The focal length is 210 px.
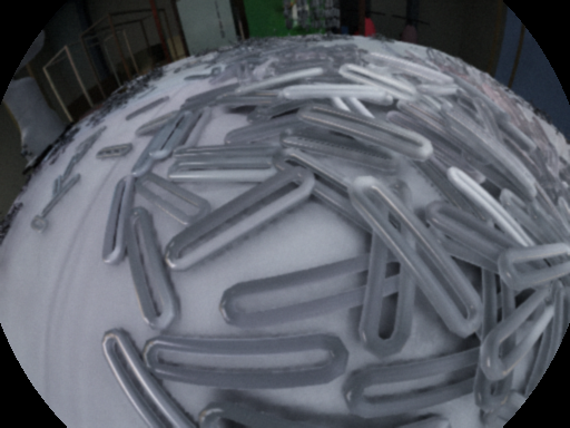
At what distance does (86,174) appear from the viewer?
0.401ft

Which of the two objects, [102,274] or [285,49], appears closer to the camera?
[102,274]

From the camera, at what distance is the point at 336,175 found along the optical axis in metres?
0.074

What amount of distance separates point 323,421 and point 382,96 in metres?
0.138

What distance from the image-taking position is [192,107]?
146mm

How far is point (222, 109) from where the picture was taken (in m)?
0.139

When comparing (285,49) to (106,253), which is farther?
(285,49)

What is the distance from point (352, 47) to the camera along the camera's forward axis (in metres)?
0.209

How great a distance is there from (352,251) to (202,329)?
0.051 meters

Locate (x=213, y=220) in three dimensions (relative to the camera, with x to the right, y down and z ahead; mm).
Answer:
(-24, 2, 66)

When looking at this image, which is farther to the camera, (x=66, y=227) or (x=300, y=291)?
(x=66, y=227)

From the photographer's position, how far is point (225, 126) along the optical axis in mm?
120

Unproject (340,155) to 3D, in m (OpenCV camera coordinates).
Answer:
(0.024, -0.025, 0.086)

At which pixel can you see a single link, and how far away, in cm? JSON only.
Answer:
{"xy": [136, 264], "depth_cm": 6.1}

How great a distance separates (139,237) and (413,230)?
0.101m

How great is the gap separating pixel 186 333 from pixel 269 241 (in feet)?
0.131

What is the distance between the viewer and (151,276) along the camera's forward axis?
0.063m

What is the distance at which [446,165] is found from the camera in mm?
82
